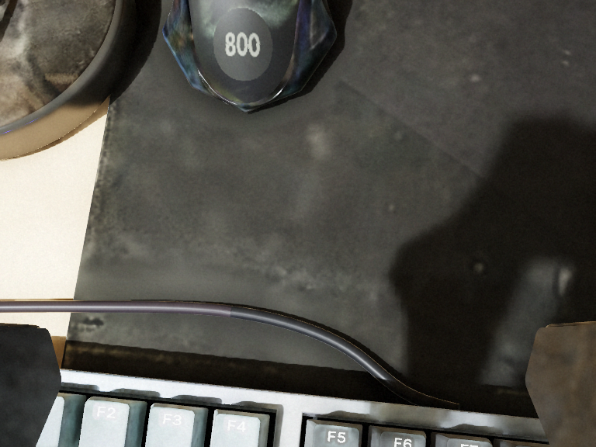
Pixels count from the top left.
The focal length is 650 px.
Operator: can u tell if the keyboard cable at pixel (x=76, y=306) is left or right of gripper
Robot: left
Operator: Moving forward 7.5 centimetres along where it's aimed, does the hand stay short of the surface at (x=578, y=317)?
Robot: yes
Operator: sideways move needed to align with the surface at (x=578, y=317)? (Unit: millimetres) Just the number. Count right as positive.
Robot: +103
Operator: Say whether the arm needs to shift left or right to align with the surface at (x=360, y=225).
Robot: right
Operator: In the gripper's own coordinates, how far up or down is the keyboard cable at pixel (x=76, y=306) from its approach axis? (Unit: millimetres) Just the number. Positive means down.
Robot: +77
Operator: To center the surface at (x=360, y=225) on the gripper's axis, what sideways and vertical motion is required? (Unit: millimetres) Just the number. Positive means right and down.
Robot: (+24, +60)
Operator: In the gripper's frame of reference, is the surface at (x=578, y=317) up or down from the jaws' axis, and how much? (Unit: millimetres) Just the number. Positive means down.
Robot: +83
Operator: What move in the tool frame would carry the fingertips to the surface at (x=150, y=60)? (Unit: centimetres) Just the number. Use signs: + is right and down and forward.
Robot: (-6.0, +1.3, +18.7)
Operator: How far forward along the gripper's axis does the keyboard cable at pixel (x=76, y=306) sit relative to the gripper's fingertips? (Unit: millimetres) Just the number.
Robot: 107
